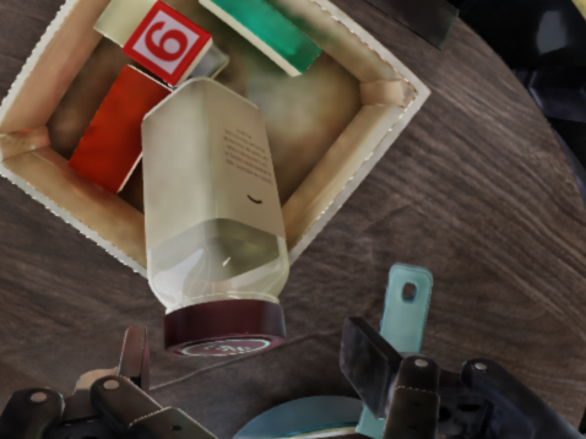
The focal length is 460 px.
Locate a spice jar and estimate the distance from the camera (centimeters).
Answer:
(220, 229), 14.8 centimeters

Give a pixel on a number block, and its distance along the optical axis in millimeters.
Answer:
(175, 52), 162 millimeters

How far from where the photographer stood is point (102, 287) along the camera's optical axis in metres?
0.239

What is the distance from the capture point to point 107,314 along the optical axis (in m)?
0.244

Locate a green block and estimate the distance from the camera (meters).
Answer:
(294, 52), 0.189 meters

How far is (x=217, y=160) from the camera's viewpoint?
0.525 feet

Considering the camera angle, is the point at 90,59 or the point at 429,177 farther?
the point at 429,177

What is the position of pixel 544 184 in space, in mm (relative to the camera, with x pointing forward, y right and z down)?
(261, 158, -24)

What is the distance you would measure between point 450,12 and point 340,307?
17.4 centimetres

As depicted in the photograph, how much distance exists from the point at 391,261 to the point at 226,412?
0.137 m

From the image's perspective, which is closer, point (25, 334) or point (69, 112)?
point (69, 112)

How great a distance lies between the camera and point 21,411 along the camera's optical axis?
3.42 inches

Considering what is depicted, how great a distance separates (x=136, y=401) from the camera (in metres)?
0.099

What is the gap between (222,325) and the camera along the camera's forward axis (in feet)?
0.458

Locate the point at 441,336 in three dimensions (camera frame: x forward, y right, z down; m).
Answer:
(0.277, 0.096, 0.070)

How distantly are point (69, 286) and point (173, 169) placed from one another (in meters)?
0.121

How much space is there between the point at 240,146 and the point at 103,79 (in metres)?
0.088

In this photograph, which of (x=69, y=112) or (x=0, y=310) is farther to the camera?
(x=0, y=310)

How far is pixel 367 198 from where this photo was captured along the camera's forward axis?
247mm

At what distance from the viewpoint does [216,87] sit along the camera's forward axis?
0.178 meters
